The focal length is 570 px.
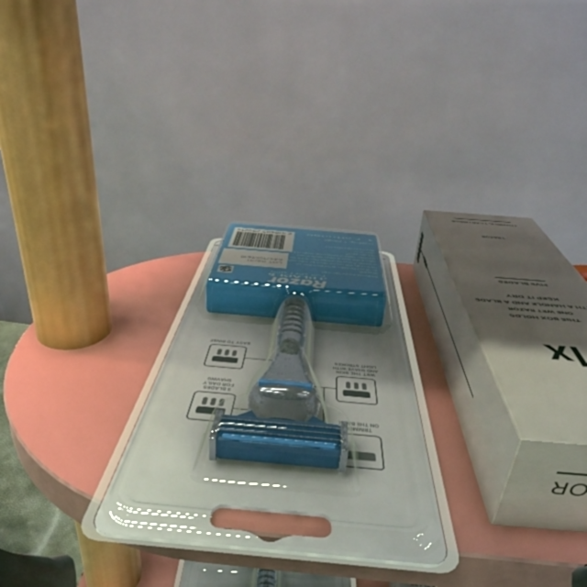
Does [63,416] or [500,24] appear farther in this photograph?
[500,24]

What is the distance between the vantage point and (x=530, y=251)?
253 millimetres

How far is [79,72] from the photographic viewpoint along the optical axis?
18.7 cm

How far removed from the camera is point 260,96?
1.520 feet

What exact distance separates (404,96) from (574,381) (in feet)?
1.086

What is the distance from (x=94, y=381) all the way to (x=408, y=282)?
162 millimetres

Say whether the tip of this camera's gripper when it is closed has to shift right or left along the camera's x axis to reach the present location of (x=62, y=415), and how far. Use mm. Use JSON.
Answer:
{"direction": "left", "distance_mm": 82}

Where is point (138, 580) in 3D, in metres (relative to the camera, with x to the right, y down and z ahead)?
(-0.087, 0.161, 0.320)

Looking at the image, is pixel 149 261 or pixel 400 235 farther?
pixel 400 235

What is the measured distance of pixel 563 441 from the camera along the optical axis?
148 millimetres

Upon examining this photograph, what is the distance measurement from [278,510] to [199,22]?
0.395m

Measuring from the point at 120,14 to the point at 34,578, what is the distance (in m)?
0.466

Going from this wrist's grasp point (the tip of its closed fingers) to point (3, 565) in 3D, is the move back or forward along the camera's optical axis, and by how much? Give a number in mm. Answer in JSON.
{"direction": "back", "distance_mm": 18}

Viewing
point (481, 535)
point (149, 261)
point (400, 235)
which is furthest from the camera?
point (400, 235)

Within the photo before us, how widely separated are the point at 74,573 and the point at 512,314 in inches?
6.58

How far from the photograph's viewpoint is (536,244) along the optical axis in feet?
0.854

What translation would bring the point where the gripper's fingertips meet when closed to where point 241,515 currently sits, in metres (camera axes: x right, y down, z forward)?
(-0.019, 0.027, 0.083)

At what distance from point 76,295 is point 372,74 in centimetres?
31.9

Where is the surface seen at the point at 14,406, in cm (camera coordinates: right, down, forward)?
(-9.6, 3.9, 19.6)

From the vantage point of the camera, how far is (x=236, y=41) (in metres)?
0.446

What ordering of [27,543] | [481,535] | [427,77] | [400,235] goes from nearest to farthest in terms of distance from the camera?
[481,535], [27,543], [427,77], [400,235]

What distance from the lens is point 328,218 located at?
1.660 feet

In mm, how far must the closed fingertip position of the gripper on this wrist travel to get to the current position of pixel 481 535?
101

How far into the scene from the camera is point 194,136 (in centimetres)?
48.6

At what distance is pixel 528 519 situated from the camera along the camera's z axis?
0.534ft

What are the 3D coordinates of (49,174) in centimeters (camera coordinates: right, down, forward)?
(-8.2, -4.0, 19.2)
